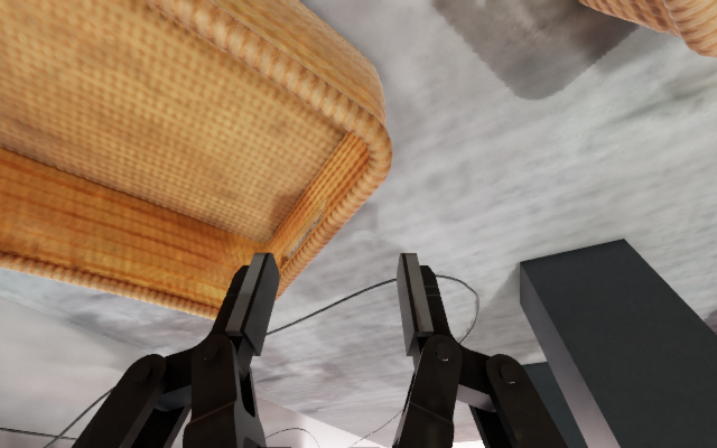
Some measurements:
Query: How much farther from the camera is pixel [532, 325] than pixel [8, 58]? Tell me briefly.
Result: 24.5 centimeters.
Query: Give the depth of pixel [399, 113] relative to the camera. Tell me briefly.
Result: Roughly 26.8 centimeters.
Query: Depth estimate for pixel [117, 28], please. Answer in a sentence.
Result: It's roughly 21.3 centimeters from the lens.
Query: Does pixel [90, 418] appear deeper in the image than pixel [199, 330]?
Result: yes
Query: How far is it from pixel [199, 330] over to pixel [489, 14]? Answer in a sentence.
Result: I'd say 72.2 centimeters.
